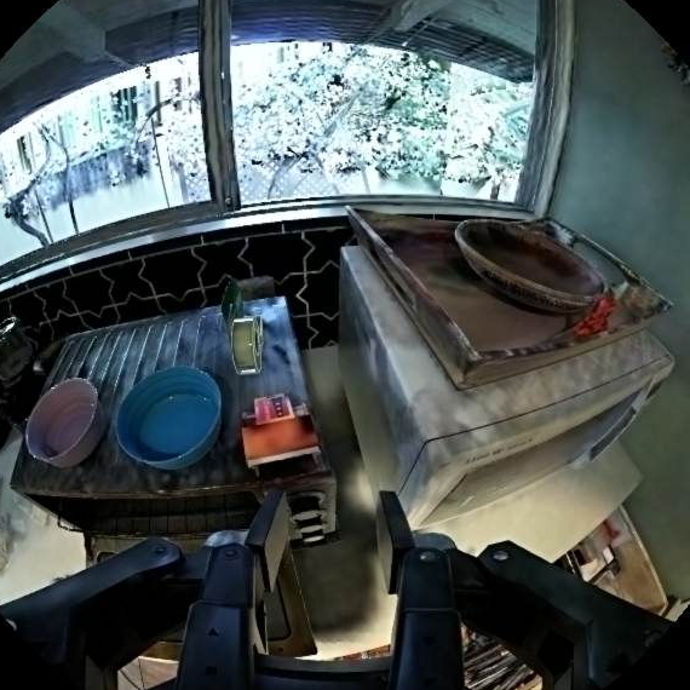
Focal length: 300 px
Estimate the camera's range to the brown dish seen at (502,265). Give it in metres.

0.43

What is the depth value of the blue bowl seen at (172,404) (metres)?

0.30

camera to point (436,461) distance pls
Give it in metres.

0.22

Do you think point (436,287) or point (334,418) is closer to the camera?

point (436,287)

